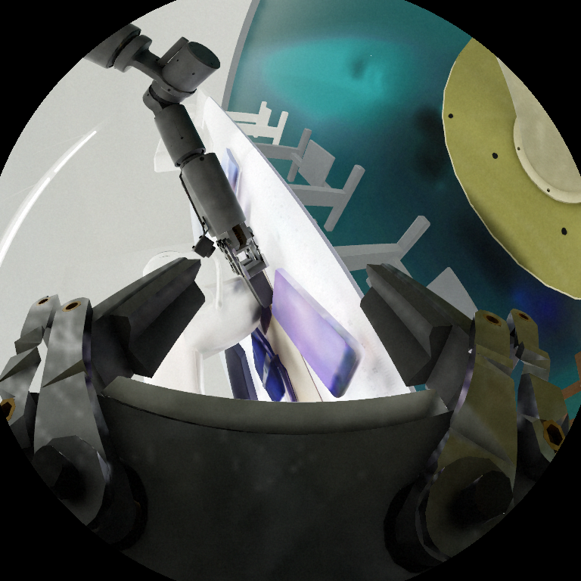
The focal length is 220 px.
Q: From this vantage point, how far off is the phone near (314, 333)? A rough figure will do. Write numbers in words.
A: Twenty-two centimetres
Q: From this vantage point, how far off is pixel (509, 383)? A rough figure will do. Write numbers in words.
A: Two centimetres
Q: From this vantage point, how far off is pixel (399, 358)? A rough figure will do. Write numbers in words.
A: Six centimetres
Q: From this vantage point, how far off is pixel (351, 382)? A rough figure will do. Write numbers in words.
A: Nineteen centimetres
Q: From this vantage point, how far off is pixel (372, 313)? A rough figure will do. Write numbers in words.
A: Nine centimetres
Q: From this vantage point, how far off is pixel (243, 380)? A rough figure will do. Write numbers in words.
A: Fifty-five centimetres
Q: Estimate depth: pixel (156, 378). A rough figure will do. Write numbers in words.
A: Twenty-four centimetres
